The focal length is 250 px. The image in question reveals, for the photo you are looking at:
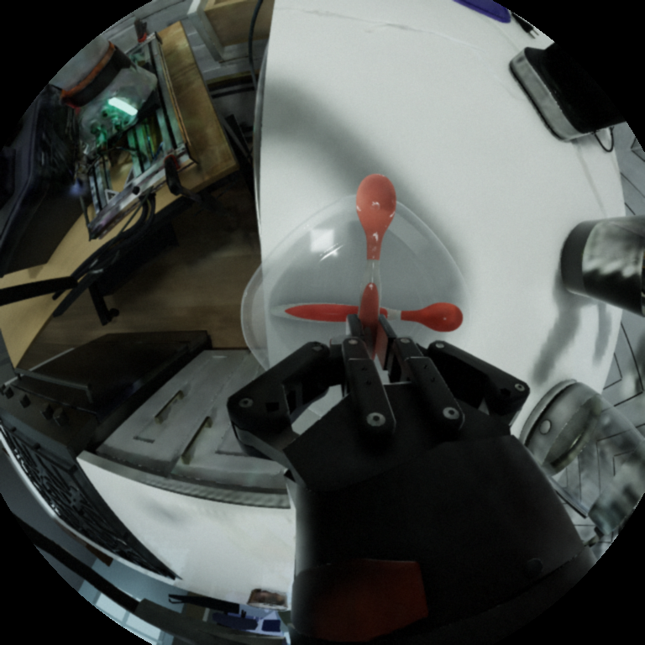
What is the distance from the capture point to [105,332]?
118.4 centimetres

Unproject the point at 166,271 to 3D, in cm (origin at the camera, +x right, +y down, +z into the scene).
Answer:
(-80.2, -26.1, 110.4)

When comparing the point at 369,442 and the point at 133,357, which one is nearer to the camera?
the point at 369,442

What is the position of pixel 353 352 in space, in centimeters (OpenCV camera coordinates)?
(1.4, 1.4, 11.6)

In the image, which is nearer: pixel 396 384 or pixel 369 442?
pixel 369 442

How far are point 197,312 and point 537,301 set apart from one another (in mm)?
1290

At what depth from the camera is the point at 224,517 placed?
316 millimetres

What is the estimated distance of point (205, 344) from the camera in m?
1.123

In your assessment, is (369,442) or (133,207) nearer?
(369,442)

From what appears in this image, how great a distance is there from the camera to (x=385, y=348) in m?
0.138

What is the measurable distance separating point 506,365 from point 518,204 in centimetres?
19.1

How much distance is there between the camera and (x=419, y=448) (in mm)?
67

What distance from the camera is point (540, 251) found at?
8.33 inches

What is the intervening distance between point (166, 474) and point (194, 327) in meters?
0.917

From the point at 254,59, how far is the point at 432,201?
1241 mm

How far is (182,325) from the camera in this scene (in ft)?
3.854

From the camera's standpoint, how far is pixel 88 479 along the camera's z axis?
322 millimetres

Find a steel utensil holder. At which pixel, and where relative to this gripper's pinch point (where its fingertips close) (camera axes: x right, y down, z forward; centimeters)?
[589, 254], offset (27.1, -7.9, -1.3)
